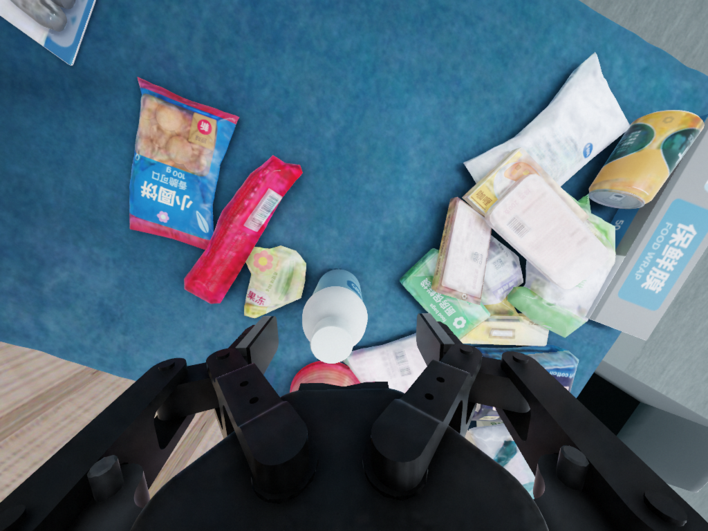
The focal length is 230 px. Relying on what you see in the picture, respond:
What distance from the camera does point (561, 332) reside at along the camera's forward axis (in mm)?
343

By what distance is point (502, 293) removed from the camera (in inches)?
13.34

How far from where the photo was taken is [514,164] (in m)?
0.27

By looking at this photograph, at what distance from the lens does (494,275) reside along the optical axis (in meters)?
0.33

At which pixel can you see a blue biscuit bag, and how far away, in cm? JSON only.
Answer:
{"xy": [166, 187], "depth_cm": 29.9}

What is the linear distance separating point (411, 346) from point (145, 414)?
32.0cm

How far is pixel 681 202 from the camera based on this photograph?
0.967ft

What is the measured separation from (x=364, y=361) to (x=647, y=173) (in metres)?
0.42

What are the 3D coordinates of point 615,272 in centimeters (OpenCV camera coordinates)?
(35.1, 0.9, 31.3)

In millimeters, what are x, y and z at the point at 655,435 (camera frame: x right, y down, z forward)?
(959, 542, 741)

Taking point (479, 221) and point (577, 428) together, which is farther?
point (479, 221)

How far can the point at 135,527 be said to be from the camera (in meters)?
0.04

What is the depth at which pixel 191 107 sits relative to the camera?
284 mm

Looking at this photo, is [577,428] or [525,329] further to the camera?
[525,329]

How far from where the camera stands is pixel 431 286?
33.1 centimetres

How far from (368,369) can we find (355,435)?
30.7 centimetres

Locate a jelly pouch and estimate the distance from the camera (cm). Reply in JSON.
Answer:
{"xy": [283, 263], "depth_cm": 32.6}

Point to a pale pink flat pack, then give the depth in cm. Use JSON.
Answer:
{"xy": [545, 236], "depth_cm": 27.7}

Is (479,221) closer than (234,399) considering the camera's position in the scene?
No

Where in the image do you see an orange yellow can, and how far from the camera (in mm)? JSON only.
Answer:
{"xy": [616, 181], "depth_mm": 284}

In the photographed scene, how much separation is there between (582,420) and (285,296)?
317 mm

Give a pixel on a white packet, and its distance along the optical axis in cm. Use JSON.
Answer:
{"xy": [574, 106], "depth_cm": 27.9}

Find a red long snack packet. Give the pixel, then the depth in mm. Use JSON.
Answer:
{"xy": [240, 240], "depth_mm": 296}
